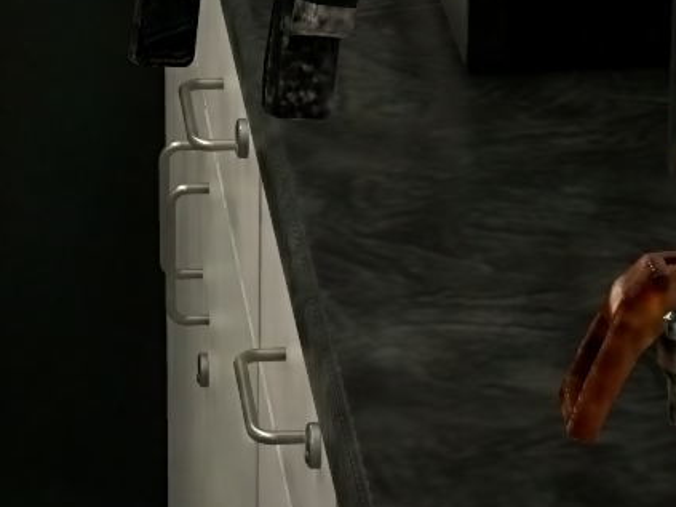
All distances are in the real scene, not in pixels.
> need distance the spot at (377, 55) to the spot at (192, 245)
Estimated: 68 centimeters.
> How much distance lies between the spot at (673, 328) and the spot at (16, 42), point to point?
Roughly 212 centimeters in a straight line.
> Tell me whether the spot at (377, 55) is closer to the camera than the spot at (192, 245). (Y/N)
Y
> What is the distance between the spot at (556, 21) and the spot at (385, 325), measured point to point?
Straight line: 35 centimeters.
